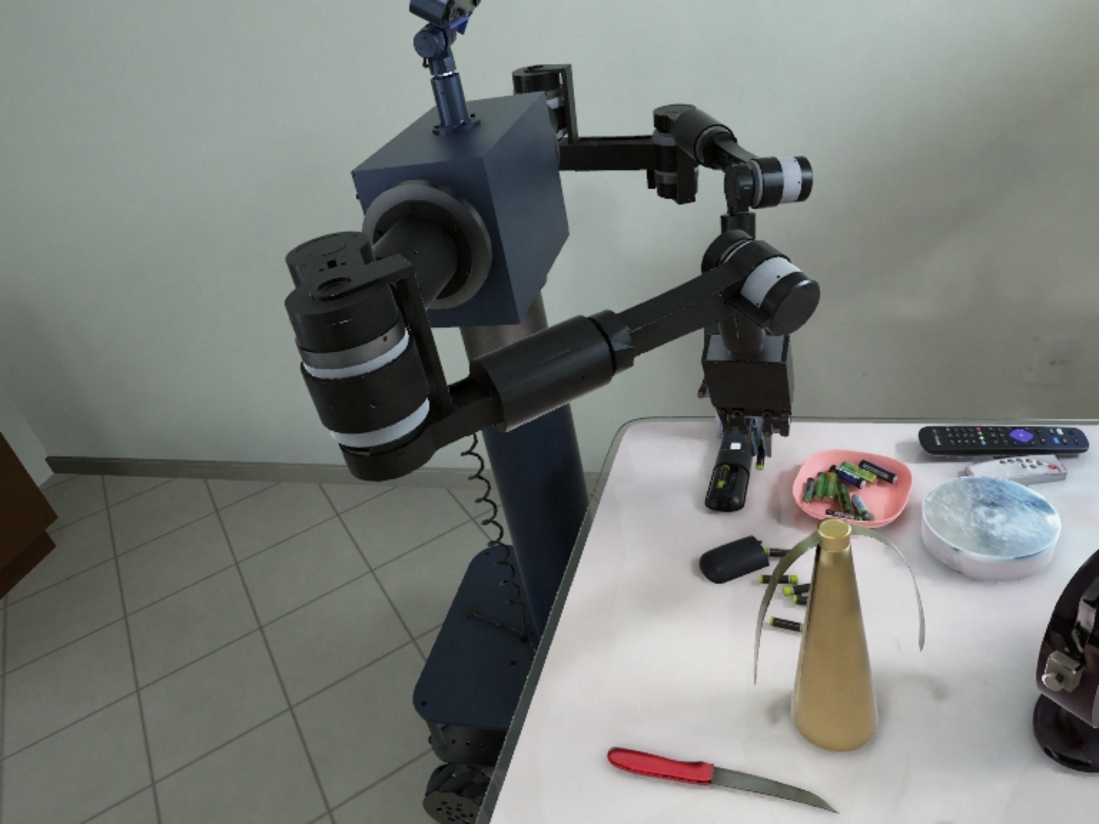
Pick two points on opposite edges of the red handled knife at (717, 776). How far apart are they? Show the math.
Actual size ≈ 20.0 cm
Endpoints: (606, 755), (819, 797)
Size in pixels = √((819 − 606)² + (797 − 755)²) = 217 px
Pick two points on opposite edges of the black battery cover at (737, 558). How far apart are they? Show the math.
Actual size ≈ 8.0 cm
Endpoints: (702, 572), (764, 548)
Size in pixels = √((764 − 702)² + (572 − 548)²) = 66 px
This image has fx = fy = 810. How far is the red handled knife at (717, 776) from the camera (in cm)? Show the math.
Depth = focal length × actual size / size in pixels = 810 × 20.0 / 217 = 74.7 cm
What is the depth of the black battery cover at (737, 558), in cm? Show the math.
Depth = focal length × actual size / size in pixels = 810 × 8.0 / 66 = 98.2 cm
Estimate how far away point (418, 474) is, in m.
2.592
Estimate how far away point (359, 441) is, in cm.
59.8
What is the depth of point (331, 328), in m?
0.548
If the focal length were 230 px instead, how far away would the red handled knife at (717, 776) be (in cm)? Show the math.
Depth = focal length × actual size / size in pixels = 230 × 20.0 / 217 = 21.2 cm
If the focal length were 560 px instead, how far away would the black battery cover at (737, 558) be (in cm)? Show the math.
Depth = focal length × actual size / size in pixels = 560 × 8.0 / 66 = 67.9 cm
